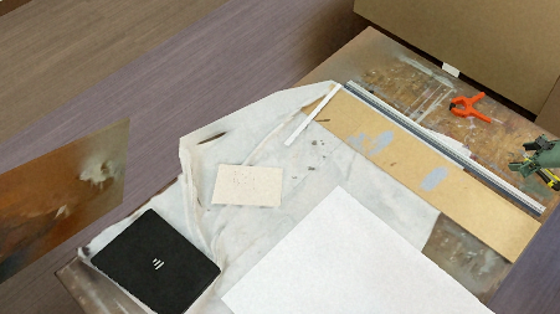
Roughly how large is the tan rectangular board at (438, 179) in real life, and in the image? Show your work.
True size: about 84.0 cm
Opposite edges: (328, 101), (527, 243)
Apparent size = sqrt((527 - 328)^2 + (243 - 101)^2) = 244 px
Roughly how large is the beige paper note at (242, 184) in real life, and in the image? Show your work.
True size: about 22.2 cm
Opposite edges: (216, 183), (281, 187)
Apparent size = sqrt((281 - 216)^2 + (187 - 183)^2) = 65 px
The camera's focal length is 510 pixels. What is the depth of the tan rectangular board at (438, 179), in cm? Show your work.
Depth = focal length * true size / apparent size = 510 * 84.0 / 244 = 175.6 cm
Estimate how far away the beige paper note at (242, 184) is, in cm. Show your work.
Depth = focal length * true size / apparent size = 510 * 22.2 / 65 = 174.2 cm
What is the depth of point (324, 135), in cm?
185.1
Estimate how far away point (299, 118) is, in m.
1.901
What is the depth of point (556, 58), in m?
2.568
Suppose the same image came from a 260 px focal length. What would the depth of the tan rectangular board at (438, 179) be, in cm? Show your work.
Depth = focal length * true size / apparent size = 260 * 84.0 / 244 = 89.5 cm
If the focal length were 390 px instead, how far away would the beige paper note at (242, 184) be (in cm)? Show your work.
Depth = focal length * true size / apparent size = 390 * 22.2 / 65 = 133.2 cm
